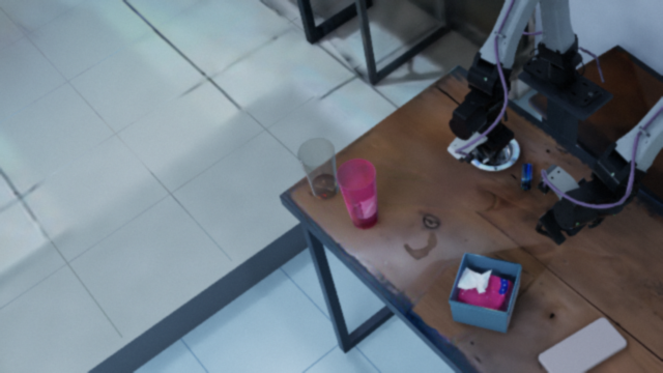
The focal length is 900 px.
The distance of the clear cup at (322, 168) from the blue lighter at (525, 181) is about 0.46 m.
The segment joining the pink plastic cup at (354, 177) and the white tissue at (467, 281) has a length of 0.35 m.
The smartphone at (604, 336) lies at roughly 1.75 m from the camera.
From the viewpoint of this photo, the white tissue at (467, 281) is 1.80 m away.
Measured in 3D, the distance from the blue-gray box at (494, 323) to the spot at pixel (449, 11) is 1.65 m.
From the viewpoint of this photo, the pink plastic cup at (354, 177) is 1.97 m away.
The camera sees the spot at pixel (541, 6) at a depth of 1.93 m.
